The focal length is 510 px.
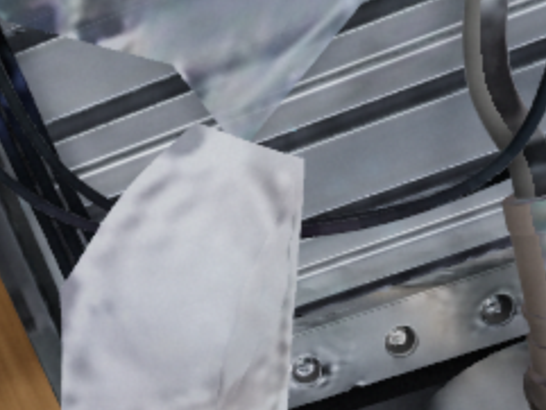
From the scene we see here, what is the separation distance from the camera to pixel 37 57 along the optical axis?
211 mm

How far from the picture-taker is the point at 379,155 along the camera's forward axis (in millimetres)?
251

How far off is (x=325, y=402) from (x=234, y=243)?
172mm

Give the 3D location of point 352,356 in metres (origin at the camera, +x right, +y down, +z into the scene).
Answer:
(0.035, 0.071, 0.246)

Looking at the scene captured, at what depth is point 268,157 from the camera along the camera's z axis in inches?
4.18

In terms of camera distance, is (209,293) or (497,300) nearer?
(209,293)

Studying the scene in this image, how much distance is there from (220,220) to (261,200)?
1.1cm

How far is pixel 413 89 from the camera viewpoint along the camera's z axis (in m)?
0.262

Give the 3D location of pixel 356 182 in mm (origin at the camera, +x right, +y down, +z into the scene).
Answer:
(36, -9, 250)

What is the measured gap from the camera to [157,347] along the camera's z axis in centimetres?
9.3

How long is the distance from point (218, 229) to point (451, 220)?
19.3cm

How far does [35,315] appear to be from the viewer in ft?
0.741

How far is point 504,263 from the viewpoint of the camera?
0.838 ft

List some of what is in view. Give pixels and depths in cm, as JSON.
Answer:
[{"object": "black cable", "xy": [311, 229], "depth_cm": 18.7}]

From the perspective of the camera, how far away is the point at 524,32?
25.6cm

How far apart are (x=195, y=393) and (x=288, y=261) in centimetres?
3.5

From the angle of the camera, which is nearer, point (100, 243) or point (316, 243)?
point (100, 243)

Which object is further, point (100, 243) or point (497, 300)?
point (497, 300)
